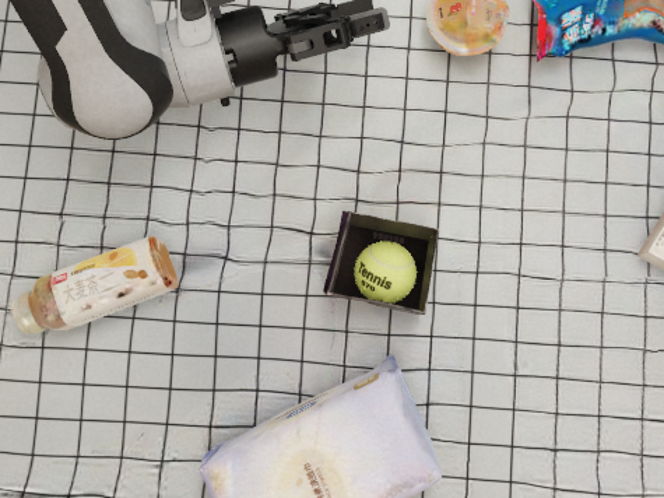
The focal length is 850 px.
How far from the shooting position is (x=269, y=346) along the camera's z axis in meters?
0.960

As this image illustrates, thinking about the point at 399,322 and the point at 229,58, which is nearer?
the point at 229,58

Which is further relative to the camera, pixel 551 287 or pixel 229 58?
pixel 551 287

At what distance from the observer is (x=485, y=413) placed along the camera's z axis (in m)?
0.943

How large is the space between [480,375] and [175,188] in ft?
1.332

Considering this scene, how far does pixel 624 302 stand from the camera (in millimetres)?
951

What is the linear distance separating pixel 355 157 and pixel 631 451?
0.447m

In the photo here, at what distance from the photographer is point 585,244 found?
961 millimetres

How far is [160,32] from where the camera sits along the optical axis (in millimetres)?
824

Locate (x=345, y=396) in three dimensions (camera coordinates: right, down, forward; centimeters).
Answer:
(1.4, 14.8, 86.3)

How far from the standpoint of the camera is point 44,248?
982mm

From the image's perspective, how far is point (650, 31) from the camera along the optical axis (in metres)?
0.944

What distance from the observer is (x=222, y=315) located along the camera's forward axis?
0.966m

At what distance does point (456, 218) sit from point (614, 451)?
30.8 centimetres

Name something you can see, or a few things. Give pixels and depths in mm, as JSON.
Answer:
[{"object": "drink bottle", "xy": [76, 283], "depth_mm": 915}, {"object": "orange fruit jelly cup", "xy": [450, 21], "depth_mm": 942}, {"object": "yellow tennis ball", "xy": [379, 279], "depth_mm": 896}, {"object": "blue snack bag", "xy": [636, 16], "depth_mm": 940}]

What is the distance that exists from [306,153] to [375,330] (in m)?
0.219

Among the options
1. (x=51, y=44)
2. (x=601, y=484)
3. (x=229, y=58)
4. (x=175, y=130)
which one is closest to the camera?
(x=51, y=44)

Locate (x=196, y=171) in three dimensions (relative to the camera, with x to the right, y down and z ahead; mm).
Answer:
(-156, -90, 985)
